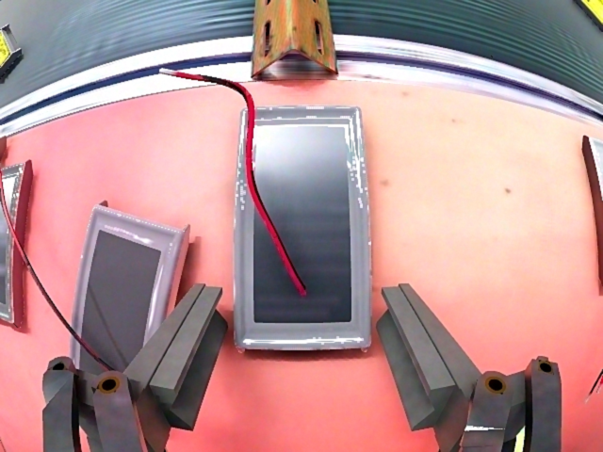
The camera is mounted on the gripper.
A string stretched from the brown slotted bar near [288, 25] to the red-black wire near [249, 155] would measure 92 mm.
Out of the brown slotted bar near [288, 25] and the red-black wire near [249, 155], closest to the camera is the red-black wire.
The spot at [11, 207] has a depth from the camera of 122 mm.
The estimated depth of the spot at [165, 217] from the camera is 135 mm.
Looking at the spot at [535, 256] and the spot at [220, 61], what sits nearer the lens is the spot at [535, 256].
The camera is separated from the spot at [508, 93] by 147 mm.
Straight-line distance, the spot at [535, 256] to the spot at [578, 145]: 114 mm.
